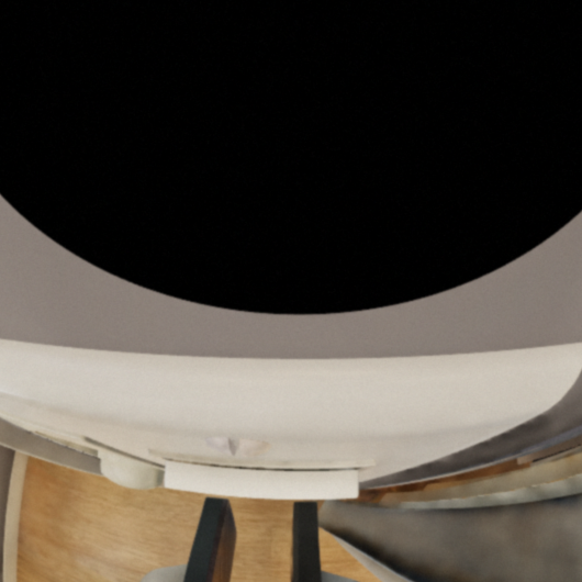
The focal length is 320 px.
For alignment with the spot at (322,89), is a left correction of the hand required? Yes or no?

No.

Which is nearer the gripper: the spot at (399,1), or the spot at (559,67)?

spot at (399,1)

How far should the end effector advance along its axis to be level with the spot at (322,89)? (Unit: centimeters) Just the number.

4.3

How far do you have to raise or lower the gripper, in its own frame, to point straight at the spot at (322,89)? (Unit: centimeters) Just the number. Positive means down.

-13.1

